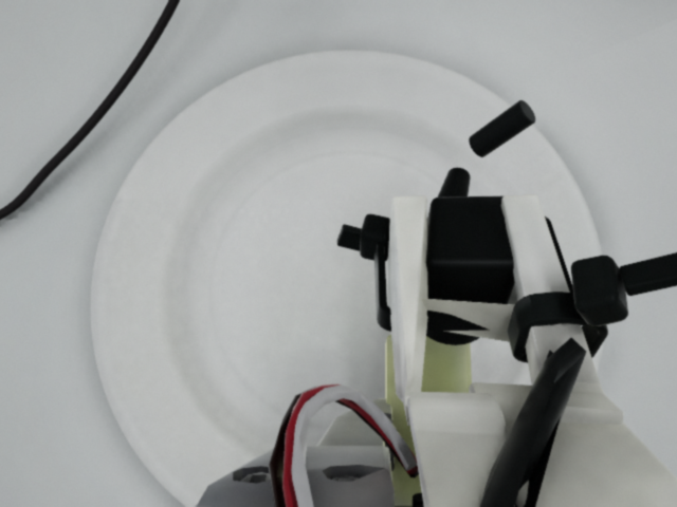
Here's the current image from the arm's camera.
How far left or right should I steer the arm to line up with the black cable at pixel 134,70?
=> It comes to 8.9 cm left.
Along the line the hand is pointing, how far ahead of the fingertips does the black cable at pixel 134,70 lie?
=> 5.0 cm.
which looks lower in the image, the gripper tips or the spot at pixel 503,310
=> In the image, the gripper tips appear lower than the spot at pixel 503,310.
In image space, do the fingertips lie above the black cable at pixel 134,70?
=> No.
